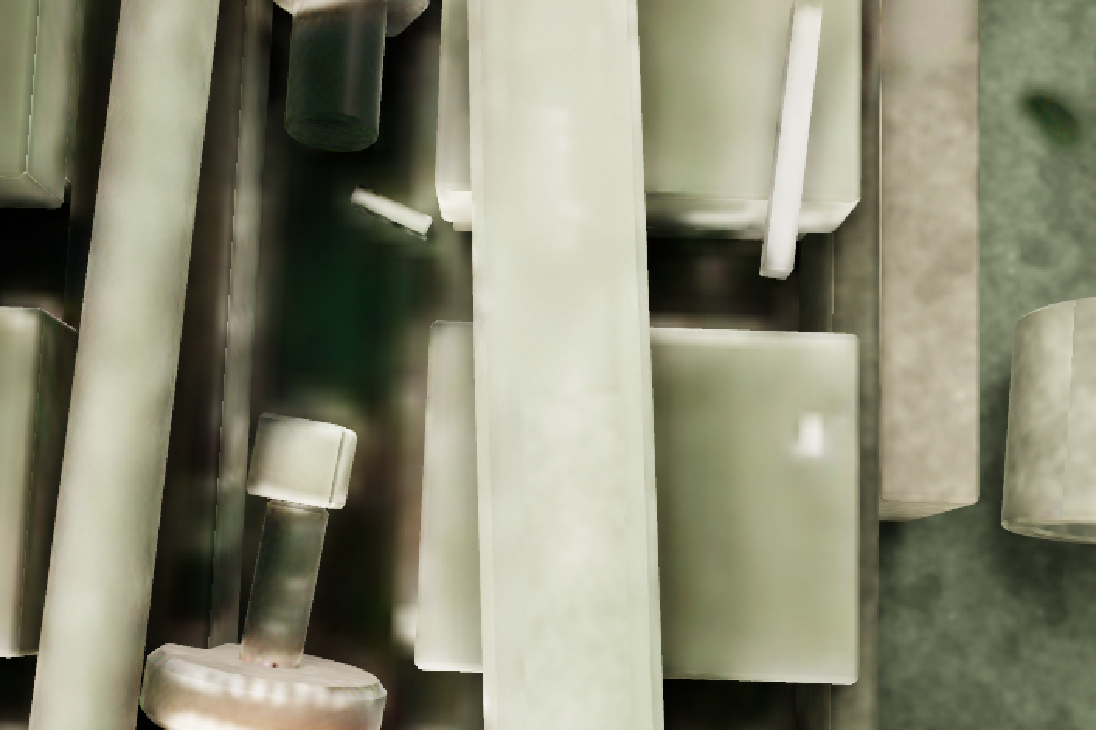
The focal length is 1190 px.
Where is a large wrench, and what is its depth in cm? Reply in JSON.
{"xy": [547, 559], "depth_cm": 14.2}
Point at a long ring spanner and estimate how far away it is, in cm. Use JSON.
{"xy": [152, 213], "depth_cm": 15.5}
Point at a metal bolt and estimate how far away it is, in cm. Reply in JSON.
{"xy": [305, 707], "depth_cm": 15.2}
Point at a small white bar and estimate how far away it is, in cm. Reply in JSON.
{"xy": [423, 227], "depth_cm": 18.6}
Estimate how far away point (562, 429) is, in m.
0.144
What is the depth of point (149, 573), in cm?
15.8
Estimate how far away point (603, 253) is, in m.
0.146
